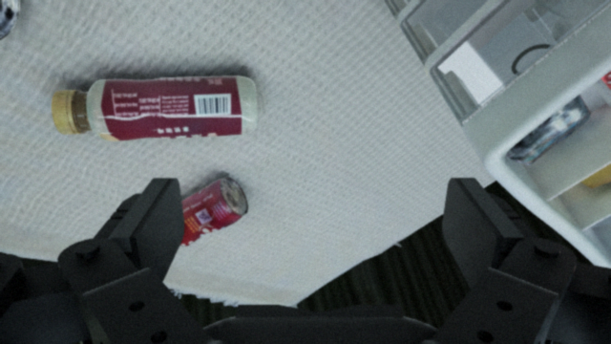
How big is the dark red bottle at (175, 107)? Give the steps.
Physical span ≈ 15.4 cm
Edges: (72, 111), (256, 105)
Apparent span = √((256 - 72)² + (111 - 105)²) = 184 px
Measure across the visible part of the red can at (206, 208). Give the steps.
Physical span ≈ 5.1 cm
Edges: (198, 191), (218, 230)
Apparent span = √((218 - 198)² + (230 - 191)²) = 44 px
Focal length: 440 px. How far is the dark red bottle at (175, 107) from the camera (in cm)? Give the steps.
Depth = focal length · physical span / apparent span = 440 · 15.4 / 184 = 36.8 cm
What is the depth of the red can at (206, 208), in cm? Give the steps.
Depth = focal length · physical span / apparent span = 440 · 5.1 / 44 = 51.0 cm
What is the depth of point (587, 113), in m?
0.24
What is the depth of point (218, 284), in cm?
68.6
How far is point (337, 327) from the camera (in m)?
0.08
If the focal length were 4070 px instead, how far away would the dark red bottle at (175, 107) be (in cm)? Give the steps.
Depth = focal length · physical span / apparent span = 4070 · 15.4 / 184 = 340.6 cm
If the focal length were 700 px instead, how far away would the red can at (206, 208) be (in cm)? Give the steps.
Depth = focal length · physical span / apparent span = 700 · 5.1 / 44 = 81.1 cm
